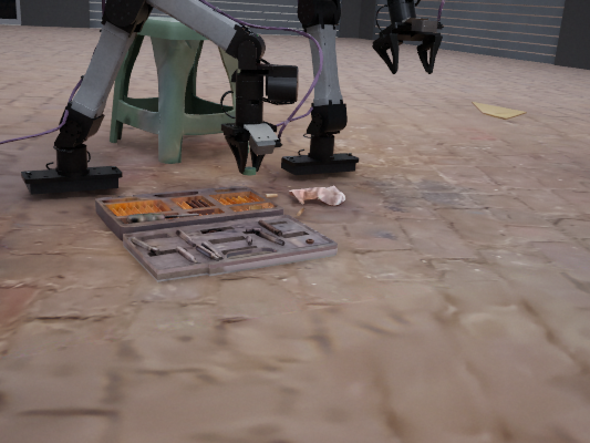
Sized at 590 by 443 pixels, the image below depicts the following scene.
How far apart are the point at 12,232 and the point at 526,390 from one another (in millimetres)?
919

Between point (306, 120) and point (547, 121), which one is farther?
point (547, 121)

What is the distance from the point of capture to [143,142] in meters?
2.020

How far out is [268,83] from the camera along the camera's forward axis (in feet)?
4.397

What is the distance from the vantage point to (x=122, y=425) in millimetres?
704

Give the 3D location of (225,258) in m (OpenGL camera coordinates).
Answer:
(-0.115, -0.061, -1.111)

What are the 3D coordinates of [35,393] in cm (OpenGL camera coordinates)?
(-28.8, -19.1, -75.1)

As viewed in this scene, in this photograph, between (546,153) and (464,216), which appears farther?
(546,153)

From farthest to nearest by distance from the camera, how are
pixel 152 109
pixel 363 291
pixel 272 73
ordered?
pixel 152 109 > pixel 272 73 > pixel 363 291

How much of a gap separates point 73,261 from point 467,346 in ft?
2.110

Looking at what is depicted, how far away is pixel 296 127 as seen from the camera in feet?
7.888

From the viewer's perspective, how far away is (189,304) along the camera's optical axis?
3.243 feet

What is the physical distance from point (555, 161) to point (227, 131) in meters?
1.232

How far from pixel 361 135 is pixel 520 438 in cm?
170.6

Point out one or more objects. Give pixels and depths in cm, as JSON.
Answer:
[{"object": "crumpled white cloth", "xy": [325, 194], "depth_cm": 149.4}, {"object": "green-handled screwdriver", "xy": [153, 216], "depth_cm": 124.9}]

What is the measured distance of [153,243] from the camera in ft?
3.863

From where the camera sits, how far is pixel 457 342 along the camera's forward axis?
92.0cm

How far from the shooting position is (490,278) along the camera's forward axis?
3.772 ft
